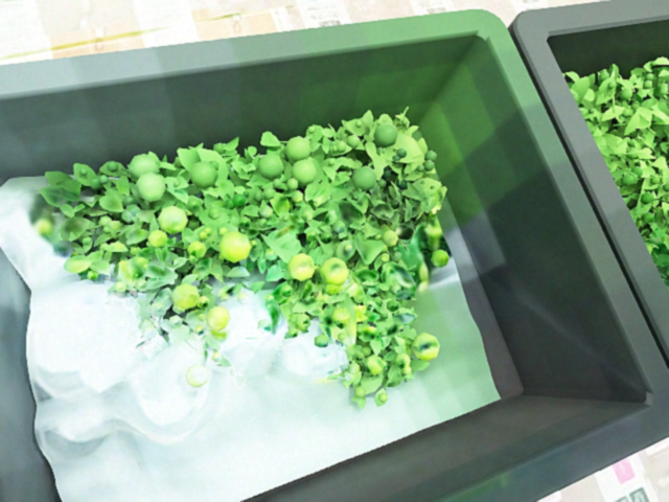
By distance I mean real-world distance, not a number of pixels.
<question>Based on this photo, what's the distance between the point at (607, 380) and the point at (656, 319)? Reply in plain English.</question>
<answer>That's roughly 40 mm.</answer>
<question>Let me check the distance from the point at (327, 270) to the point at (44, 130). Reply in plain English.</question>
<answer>They're about 156 mm apart.</answer>
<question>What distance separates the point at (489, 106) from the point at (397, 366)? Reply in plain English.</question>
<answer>Straight line: 163 mm.</answer>
